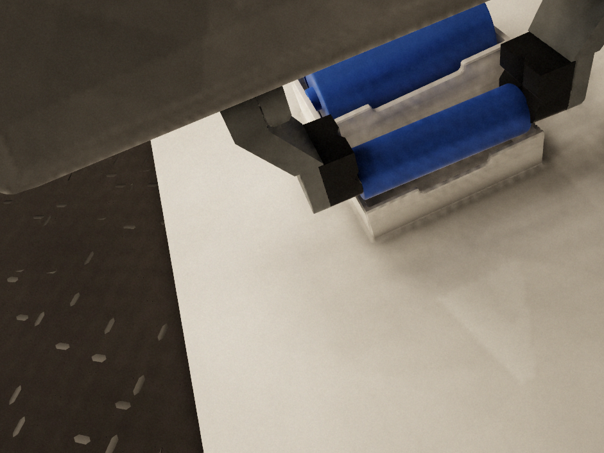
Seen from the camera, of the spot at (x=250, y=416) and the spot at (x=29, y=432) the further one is the spot at (x=29, y=432).
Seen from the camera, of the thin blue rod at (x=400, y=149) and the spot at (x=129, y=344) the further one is the spot at (x=129, y=344).
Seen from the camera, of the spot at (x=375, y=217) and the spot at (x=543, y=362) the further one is the spot at (x=375, y=217).
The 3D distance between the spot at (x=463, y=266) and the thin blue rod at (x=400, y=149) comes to 36 millimetres.
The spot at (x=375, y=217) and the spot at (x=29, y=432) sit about 121 millimetres from each other.
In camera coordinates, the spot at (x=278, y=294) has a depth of 149 millimetres.
